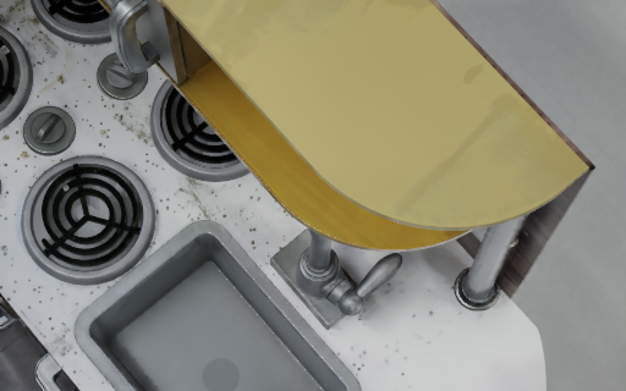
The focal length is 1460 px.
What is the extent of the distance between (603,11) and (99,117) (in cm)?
95.3

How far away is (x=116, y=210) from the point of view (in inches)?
58.33

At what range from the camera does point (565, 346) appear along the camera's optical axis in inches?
79.85

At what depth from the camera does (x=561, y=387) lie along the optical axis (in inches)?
79.16

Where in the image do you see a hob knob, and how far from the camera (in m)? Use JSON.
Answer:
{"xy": [51, 133], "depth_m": 1.499}

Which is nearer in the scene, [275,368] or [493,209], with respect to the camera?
[493,209]

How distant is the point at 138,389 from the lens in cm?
146.5

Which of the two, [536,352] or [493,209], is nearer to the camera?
[493,209]

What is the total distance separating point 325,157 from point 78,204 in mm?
490

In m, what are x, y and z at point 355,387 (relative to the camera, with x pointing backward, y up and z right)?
(-1.434, -0.189, 0.041)

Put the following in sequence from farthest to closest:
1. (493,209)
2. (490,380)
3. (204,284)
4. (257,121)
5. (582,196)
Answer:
(582,196)
(204,284)
(490,380)
(257,121)
(493,209)

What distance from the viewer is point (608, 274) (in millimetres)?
2060

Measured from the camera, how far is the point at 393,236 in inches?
48.32

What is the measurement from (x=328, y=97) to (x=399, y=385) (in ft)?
1.479

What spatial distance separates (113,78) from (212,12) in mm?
444

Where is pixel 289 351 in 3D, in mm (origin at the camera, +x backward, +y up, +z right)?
(-1513, -161, -25)

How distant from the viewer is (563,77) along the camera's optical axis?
7.050 ft

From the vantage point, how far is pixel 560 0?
2.186m

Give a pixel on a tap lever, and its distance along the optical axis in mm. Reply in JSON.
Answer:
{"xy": [368, 285], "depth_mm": 1412}
